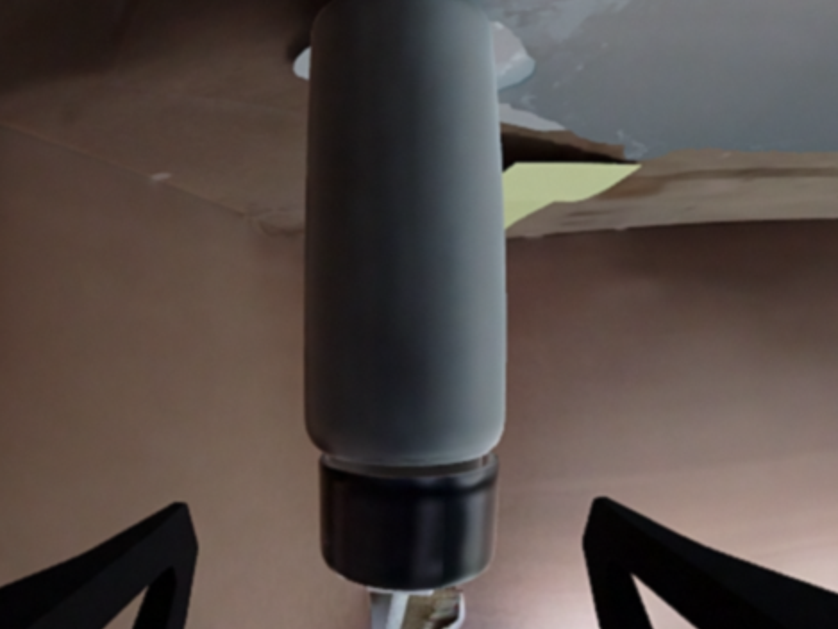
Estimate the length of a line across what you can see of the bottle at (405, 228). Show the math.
Actual span ~ 6.0 cm
Endpoints: (304, 228), (503, 228)
Apparent span = 503 - 304 = 199 px
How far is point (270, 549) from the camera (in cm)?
43.8
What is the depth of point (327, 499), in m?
0.16
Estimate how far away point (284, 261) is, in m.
0.50
